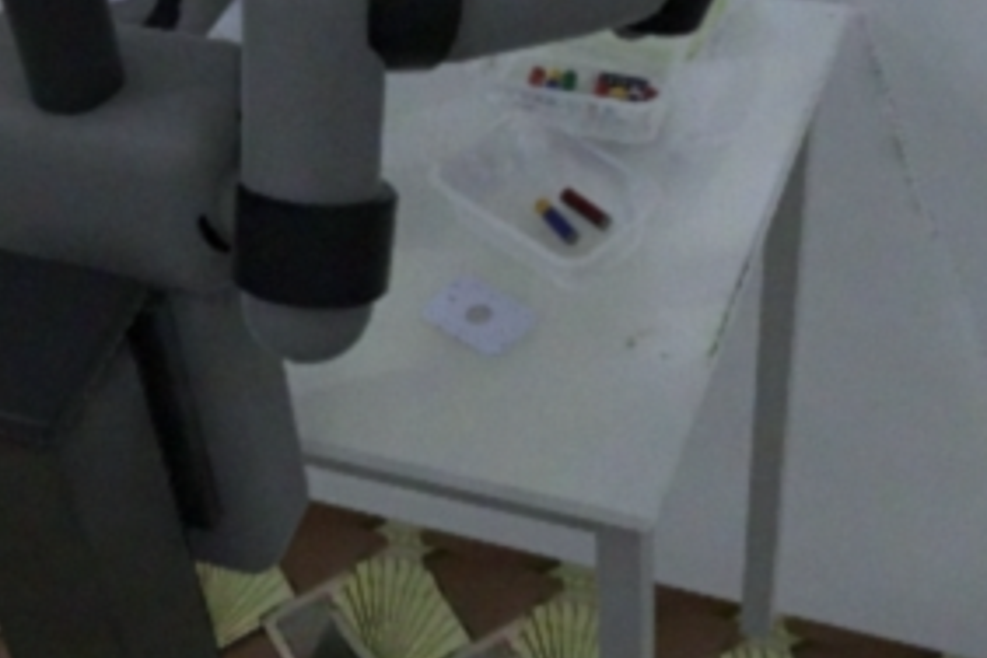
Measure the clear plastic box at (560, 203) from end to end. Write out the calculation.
Real size ≈ 16.9 cm
Edges: (463, 143), (633, 249)
Size in pixels = √((633 - 463)² + (249 - 143)²) = 200 px
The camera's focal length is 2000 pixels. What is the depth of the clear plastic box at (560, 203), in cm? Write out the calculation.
Depth = focal length × real size / size in pixels = 2000 × 16.9 / 200 = 169.0 cm
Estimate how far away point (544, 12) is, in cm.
116.1
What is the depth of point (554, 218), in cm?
161.0
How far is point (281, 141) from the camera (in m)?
1.116
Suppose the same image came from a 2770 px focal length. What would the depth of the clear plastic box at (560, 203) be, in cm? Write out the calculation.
Depth = focal length × real size / size in pixels = 2770 × 16.9 / 200 = 234.1 cm
